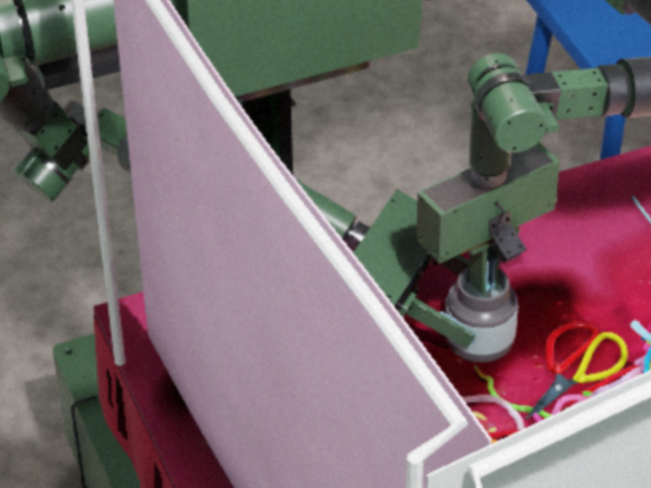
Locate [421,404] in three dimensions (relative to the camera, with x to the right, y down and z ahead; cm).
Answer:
(7.3, 12.2, 156.5)

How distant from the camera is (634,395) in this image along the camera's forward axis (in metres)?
1.496

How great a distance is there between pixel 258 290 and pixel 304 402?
0.358 feet

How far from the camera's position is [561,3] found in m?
3.264

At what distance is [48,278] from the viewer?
3.469m

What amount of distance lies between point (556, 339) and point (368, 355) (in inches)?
29.01

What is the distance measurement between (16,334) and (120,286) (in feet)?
0.636

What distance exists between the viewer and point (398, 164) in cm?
366.9

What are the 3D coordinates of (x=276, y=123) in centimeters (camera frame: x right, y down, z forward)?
(-6.4, -15.7, 267.7)

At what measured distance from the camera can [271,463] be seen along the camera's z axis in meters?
2.003

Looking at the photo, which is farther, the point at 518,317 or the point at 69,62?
the point at 518,317

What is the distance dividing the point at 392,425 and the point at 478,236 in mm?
570

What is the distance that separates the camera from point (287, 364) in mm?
1841

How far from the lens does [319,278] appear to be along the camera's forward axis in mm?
1684

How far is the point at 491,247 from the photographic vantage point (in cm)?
223.8

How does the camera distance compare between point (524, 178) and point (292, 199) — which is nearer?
point (292, 199)

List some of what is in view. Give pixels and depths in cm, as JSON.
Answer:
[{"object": "scissors", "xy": [565, 385], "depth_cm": 227.9}]

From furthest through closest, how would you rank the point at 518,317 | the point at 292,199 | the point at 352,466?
the point at 518,317 → the point at 352,466 → the point at 292,199
